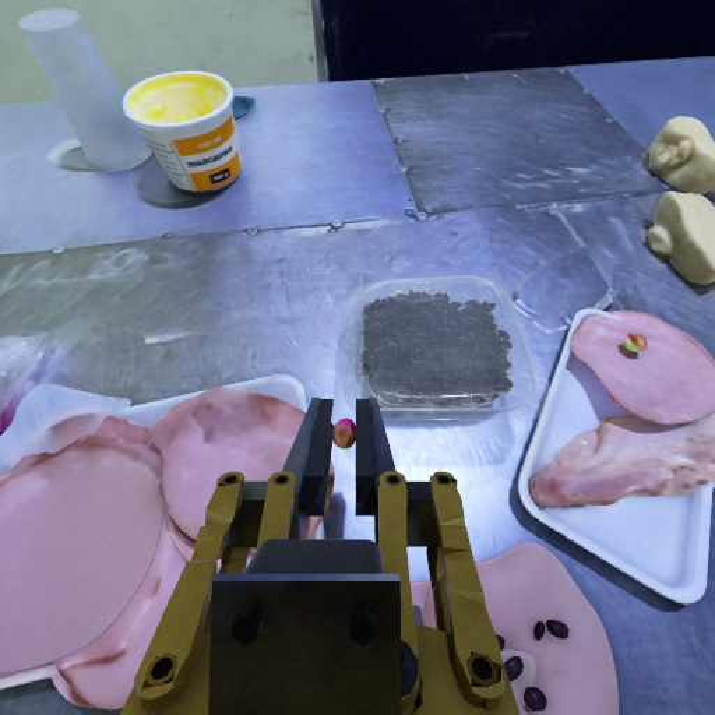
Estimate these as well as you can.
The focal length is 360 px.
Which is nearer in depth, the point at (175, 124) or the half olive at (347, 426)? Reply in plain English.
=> The half olive at (347, 426) is closest.
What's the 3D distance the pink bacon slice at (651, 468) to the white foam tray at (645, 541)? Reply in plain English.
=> I'd say 5.5 cm.
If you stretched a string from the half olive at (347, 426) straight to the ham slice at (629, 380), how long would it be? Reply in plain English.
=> Just about 25.5 cm.
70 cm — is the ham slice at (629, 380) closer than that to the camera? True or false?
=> true
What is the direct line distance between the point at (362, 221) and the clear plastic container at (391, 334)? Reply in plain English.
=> I'd say 21.7 cm.
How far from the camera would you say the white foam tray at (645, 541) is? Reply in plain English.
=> The white foam tray at (645, 541) sits about 25.7 cm away.
